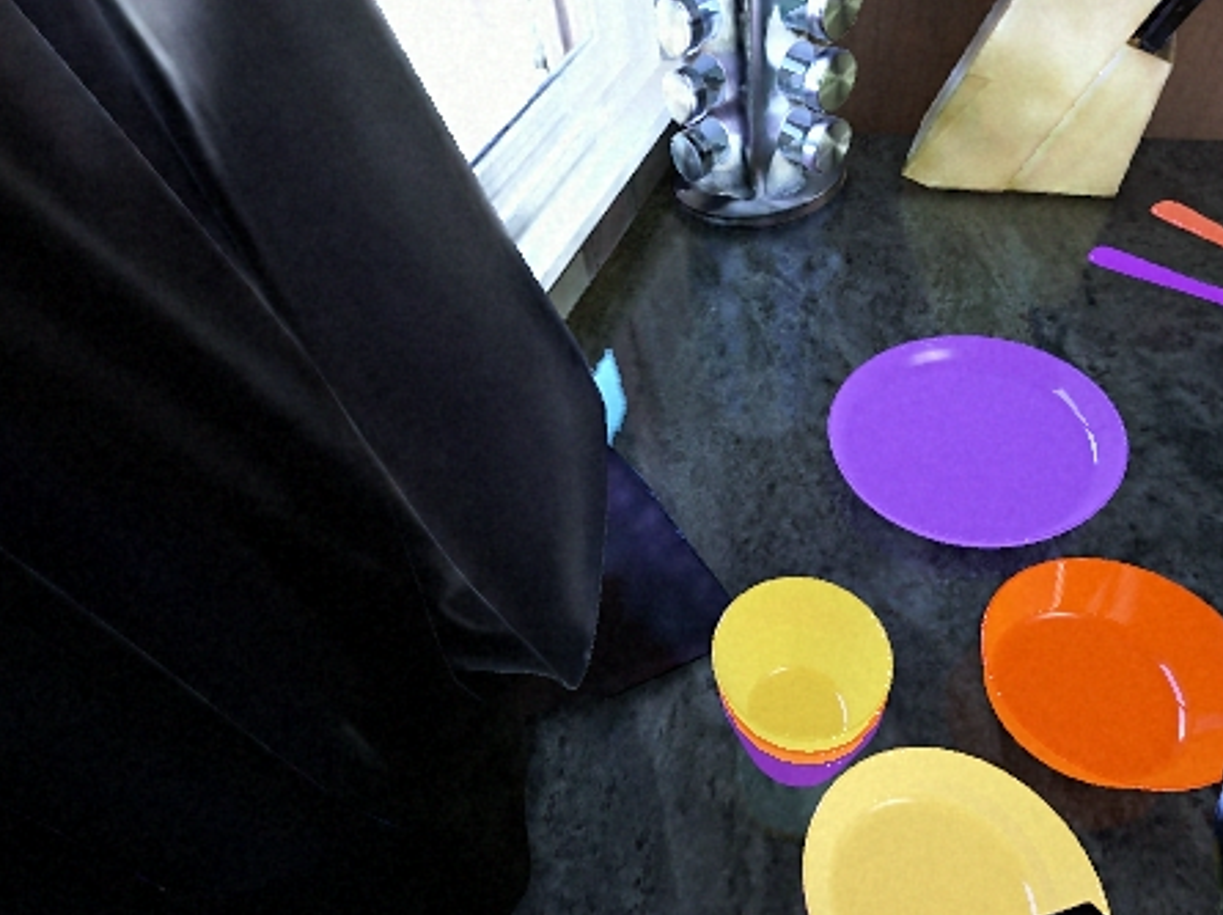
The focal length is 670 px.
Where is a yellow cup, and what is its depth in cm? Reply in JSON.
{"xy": [817, 671], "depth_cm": 36.9}
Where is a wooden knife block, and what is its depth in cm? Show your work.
Pixel: (1070, 56)
Edges: (972, 40), (1148, 118)
Apparent size = √((1148 − 972)² + (118 − 40)²) = 193 px
True size ≈ 15.9 cm
Depth = focal length × true size / apparent size = 670 × 15.9 / 193 = 55.2 cm
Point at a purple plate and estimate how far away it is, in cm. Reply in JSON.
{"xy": [955, 405], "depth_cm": 49.9}
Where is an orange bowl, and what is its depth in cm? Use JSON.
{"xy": [1070, 666], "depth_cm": 37.9}
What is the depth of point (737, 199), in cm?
68.0
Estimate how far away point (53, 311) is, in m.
0.210
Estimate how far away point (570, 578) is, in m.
0.394
